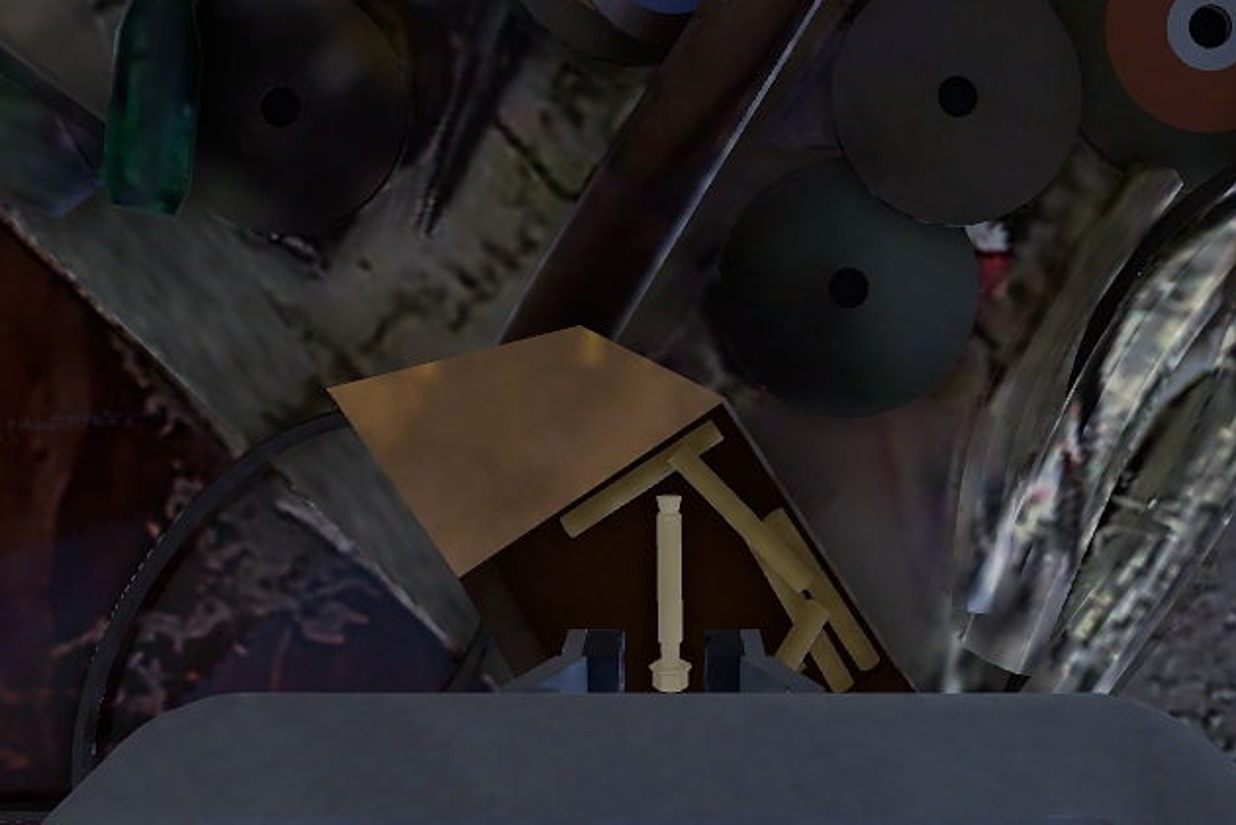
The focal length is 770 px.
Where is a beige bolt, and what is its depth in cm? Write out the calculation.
Location: (668, 584)
Edges: (668, 495), (668, 667)
Apparent size = 667 − 495 = 172 px
True size ≈ 5.7 cm
Depth = focal length × true size ÷ apparent size = 770 × 5.7 ÷ 172 = 25.5 cm
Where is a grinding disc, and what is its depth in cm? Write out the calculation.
Location: (921, 112)
Edges: (830, 102), (1080, 102)
Apparent size = 1080 − 830 = 250 px
True size ≈ 8.6 cm
Depth = focal length × true size ÷ apparent size = 770 × 8.6 ÷ 250 = 26.5 cm
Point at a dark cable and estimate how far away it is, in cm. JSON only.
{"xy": [91, 698], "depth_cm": 26.7}
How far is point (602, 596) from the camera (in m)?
0.262
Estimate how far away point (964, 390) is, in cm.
27.1
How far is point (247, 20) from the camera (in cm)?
26.1
